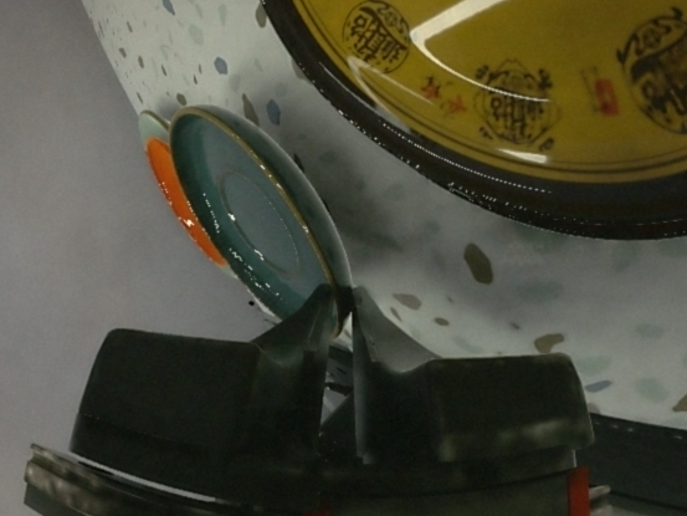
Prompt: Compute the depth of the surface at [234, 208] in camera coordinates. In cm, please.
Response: around 18.8cm

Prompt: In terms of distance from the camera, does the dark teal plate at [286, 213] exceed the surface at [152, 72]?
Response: no

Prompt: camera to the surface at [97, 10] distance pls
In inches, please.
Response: around 10.5in

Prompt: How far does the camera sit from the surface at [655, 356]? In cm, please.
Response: around 8.6cm

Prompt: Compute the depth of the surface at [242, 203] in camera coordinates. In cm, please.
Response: around 17.4cm

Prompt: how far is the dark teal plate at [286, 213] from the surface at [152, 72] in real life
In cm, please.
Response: around 24.2cm

